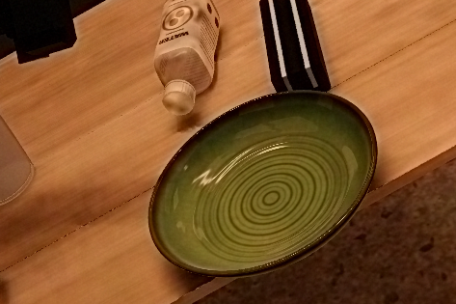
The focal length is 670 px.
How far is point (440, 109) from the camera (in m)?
0.575
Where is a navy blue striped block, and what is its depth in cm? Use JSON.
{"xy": [304, 60], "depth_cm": 63.8}
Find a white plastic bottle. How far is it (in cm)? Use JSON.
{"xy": [179, 58], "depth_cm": 69.0}
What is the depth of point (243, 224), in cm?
56.3
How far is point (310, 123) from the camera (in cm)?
59.8
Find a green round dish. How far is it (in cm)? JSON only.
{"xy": [223, 185], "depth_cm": 60.4}
